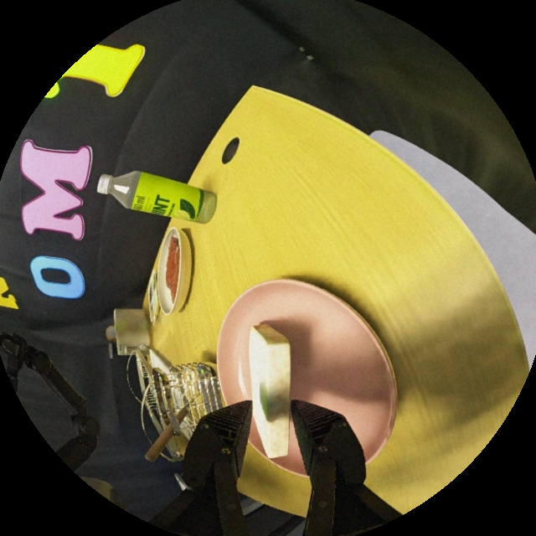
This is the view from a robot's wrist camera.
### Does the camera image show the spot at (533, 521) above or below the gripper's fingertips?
The spot at (533, 521) appears below the gripper's fingertips in the camera image.

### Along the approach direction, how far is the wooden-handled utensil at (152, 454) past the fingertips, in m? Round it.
I'd say 0.02 meters.

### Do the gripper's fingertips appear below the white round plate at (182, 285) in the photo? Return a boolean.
True.

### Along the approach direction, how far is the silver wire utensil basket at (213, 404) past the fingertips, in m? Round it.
I'd say 0.15 meters.

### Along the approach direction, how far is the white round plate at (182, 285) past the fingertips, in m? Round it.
I'd say 0.21 meters.

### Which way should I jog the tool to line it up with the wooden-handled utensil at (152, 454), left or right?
I'd say left.

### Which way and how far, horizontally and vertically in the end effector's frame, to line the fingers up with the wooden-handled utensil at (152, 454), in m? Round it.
Aligning the claw with the wooden-handled utensil at (152, 454) in the tool frame takes 0.15 meters left and 0.13 meters down.

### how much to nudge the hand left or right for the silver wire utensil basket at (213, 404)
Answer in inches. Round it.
For the silver wire utensil basket at (213, 404): 4 inches left.

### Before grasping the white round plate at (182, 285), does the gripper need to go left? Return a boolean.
true

